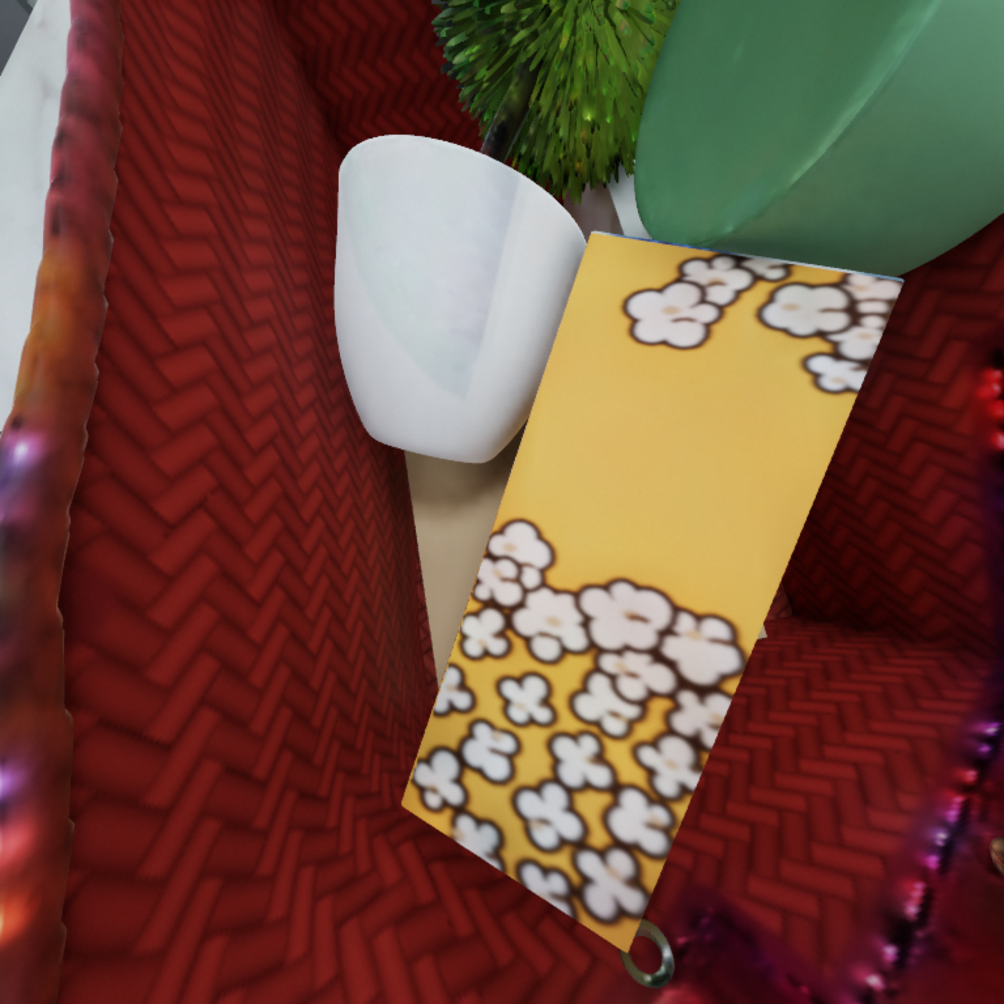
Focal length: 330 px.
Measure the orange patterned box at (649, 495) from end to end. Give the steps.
Physical span ≈ 16.5 cm
Endpoints: (496, 867), (748, 255)
Apparent span = sqrt((748 - 496)^2 + (867 - 255)^2) = 662 px
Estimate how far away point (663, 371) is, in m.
0.091
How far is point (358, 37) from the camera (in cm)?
15.7
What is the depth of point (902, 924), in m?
0.074
